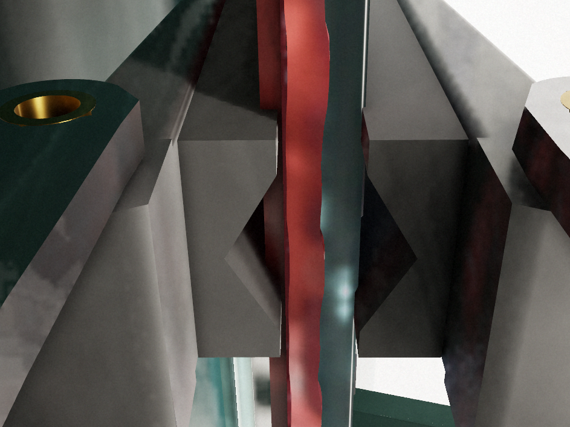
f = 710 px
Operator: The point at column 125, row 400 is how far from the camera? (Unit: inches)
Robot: Roughly 2.0in from the viewpoint.
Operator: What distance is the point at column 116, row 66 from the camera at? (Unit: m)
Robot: 0.233m or so.
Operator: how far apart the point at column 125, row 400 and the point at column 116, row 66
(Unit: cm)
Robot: I get 19.8cm.
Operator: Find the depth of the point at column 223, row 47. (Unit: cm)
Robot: Its depth is about 7.5cm.
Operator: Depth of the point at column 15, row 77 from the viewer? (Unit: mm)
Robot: Roughly 182mm.
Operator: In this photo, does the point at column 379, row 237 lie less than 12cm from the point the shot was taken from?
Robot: Yes.
